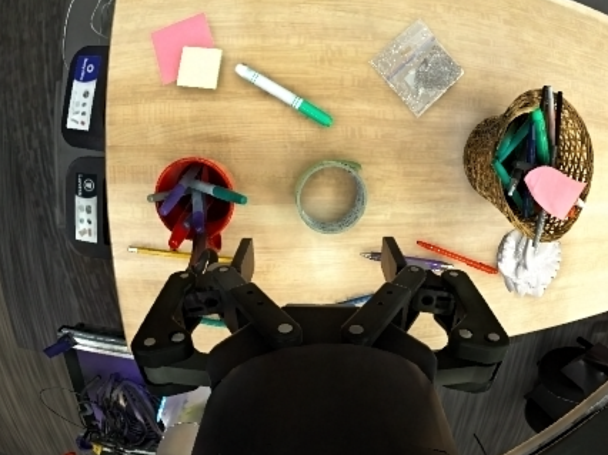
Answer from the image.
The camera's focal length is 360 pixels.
Q: Along the approach vector, what's the offset from the TCP to the pink sticky note at [167, 53] (millimetres)?
A: 249
Q: what in-plane offset gets the end effector aligned with the pink sticky note at [167, 53] in the wrist cam view
[millimetres] Positive means right and down.
A: -191, -143
Q: What is the fingertip distance to the wicker basket at [481, 150] (millimetres)?
A: 295
Q: How far forward must the end effector still travel before its fingertips come level with the spot at pixel [403, 146] (millimetres)?
A: 257
Q: To aim at the spot at pixel [403, 146], where should the TCP go, across and up or down (millimetres)? Use signs: + is right and down.
A: 115, -16
